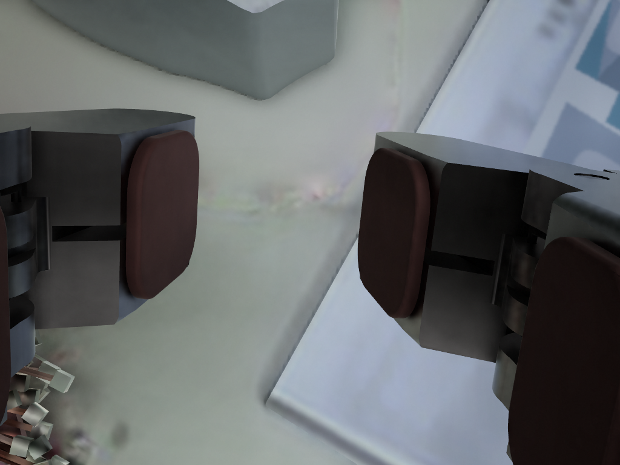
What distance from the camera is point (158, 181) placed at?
118mm

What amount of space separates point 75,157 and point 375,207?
5.8 centimetres

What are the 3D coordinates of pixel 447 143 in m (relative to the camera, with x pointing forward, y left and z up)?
(0.137, -0.028, 0.019)

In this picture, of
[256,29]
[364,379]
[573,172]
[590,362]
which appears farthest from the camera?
[364,379]

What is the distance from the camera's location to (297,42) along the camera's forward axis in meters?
0.252

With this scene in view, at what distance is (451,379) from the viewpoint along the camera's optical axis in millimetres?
265

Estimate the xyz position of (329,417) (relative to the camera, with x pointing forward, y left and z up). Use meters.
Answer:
(0.262, -0.008, -0.074)

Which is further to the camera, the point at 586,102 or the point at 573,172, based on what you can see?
the point at 586,102

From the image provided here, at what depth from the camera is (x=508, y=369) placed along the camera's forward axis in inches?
3.95

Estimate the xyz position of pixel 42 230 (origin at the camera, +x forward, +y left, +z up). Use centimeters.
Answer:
(10.5, 4.3, 0.0)

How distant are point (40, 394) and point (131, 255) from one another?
0.162 m

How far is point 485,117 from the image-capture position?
275 mm

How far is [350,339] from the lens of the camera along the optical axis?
0.871ft

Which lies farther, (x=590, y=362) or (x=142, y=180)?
(x=142, y=180)

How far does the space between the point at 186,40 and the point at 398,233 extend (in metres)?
0.159

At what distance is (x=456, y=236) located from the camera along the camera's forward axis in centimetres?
11.0

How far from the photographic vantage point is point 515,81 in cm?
27.7

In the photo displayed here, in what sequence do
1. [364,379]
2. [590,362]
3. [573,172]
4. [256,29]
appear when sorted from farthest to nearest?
[364,379], [256,29], [573,172], [590,362]

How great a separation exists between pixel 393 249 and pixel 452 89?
0.564ft

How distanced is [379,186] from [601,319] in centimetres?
7.3

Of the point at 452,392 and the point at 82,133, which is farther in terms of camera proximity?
the point at 452,392

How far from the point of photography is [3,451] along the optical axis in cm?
24.2

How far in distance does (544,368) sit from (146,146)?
0.073m
